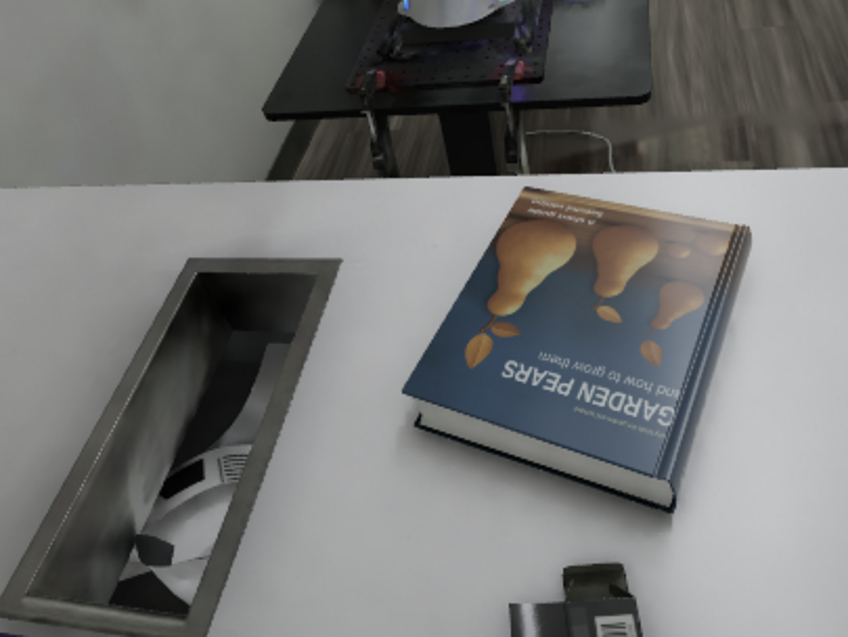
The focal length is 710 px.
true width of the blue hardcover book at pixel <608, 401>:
7.7 inches
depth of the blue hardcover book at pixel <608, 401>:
18.5 inches
